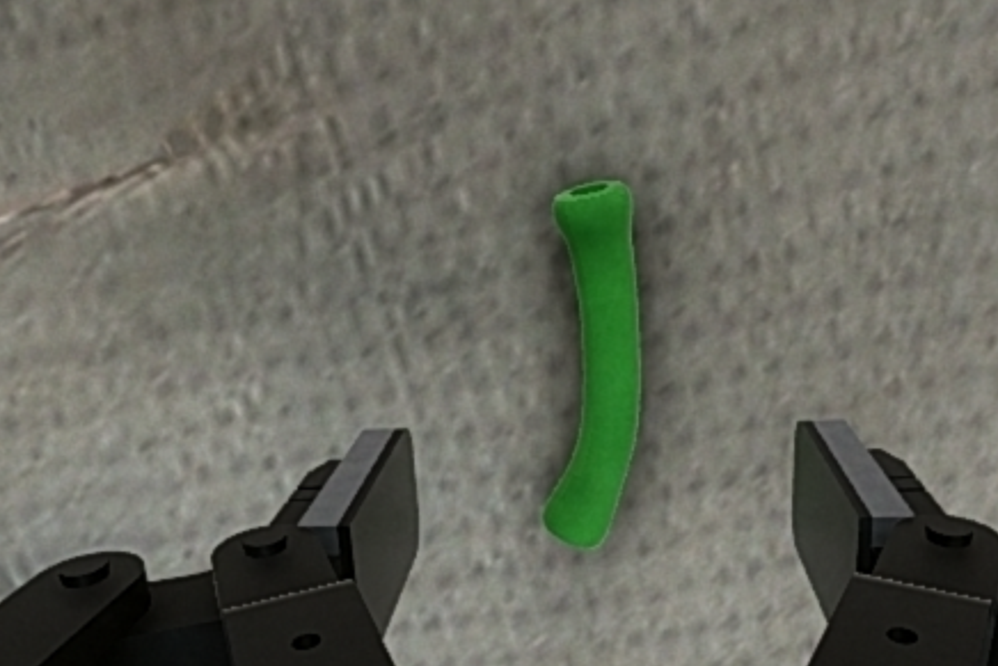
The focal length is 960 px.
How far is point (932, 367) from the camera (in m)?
0.211
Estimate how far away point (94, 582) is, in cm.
10.3
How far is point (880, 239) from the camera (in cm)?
20.4
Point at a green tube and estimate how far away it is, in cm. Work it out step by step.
Pixel: (593, 264)
Edge pixels: (588, 548), (599, 181)
Apparent span = sqrt((599 - 588)^2 + (548 - 181)^2) = 367 px
True span: about 7.9 cm
Depth = focal length * true span / apparent span = 960 * 7.9 / 367 = 20.7 cm
